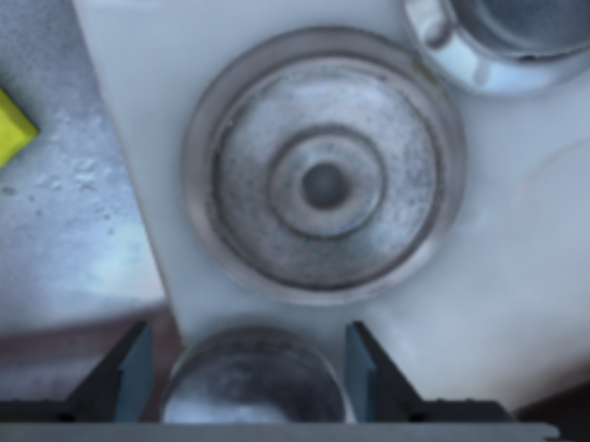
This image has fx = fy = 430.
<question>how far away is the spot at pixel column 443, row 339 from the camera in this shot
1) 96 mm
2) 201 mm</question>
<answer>2</answer>
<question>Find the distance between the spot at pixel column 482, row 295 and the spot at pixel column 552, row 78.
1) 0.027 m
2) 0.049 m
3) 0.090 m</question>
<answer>3</answer>
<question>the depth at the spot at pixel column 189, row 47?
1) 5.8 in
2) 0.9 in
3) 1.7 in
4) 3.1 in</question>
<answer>1</answer>
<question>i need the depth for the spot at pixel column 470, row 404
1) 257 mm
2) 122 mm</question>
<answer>2</answer>
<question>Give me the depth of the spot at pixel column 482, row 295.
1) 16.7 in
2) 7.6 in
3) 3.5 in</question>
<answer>2</answer>
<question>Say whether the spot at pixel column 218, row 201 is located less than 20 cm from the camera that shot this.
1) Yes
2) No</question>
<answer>1</answer>
